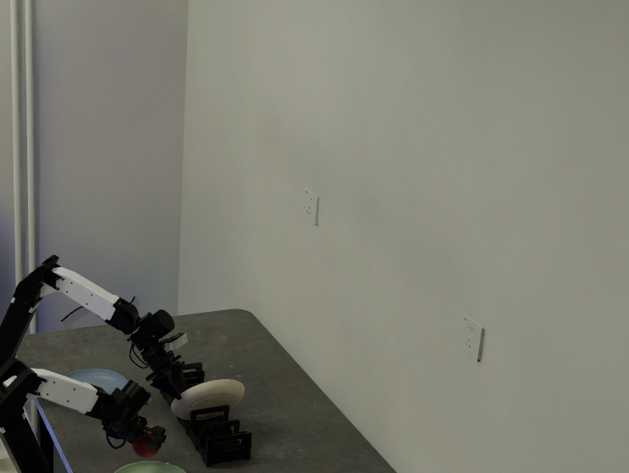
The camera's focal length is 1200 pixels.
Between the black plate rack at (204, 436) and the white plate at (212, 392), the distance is 0.1 m.
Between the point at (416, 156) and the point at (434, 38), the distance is 0.3 m.
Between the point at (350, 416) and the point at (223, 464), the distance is 0.4 m.
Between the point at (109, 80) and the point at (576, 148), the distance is 2.2 m.
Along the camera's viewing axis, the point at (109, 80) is 4.1 m out.
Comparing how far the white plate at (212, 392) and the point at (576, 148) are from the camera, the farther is the white plate at (212, 392).
